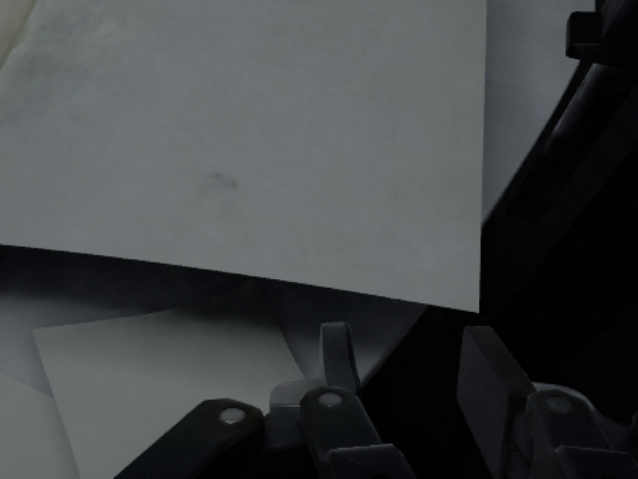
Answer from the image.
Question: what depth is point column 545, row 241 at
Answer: About 113.6 centimeters.

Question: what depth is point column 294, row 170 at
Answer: About 22.5 centimeters.

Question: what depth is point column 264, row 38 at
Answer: About 25.7 centimeters.

